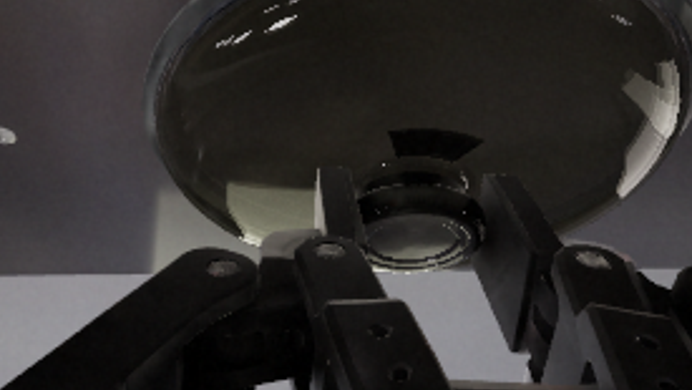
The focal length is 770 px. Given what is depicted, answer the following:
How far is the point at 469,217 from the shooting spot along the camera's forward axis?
16.0cm

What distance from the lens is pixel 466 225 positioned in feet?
0.53

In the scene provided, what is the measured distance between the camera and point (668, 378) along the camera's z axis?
9.4 centimetres

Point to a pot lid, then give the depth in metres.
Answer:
(373, 33), 0.137 metres

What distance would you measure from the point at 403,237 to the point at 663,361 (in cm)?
7.6

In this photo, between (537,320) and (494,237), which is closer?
(537,320)

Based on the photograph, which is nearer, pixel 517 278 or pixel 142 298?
pixel 142 298

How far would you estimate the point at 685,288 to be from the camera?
125 mm

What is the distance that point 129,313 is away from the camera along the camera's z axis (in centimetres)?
10.3

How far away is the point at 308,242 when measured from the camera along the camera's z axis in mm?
126

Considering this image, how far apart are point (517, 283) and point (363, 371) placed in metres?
0.06

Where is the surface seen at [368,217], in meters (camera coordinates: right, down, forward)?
(0.004, 0.005, 0.159)

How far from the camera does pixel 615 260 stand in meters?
0.13

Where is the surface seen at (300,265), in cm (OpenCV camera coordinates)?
(-0.7, 1.1, 12.0)

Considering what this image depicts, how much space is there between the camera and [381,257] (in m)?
0.18

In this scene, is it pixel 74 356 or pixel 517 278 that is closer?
pixel 74 356

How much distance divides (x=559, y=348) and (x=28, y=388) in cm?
7.7
